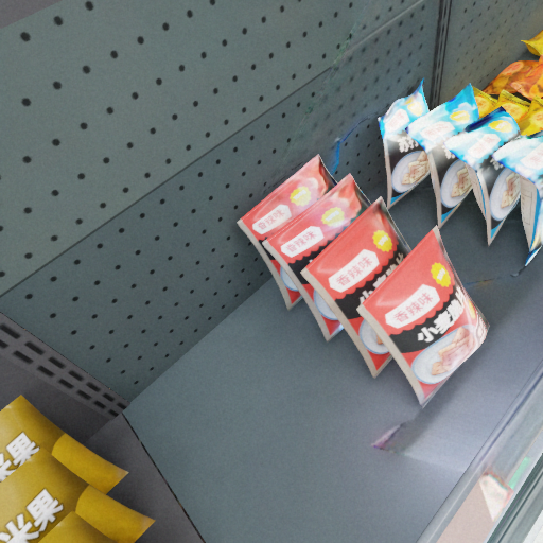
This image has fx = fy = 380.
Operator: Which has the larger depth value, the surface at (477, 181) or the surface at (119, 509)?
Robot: the surface at (477, 181)
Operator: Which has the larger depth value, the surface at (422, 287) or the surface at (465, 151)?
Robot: the surface at (465, 151)
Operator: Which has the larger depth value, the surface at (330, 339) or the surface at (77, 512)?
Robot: the surface at (330, 339)
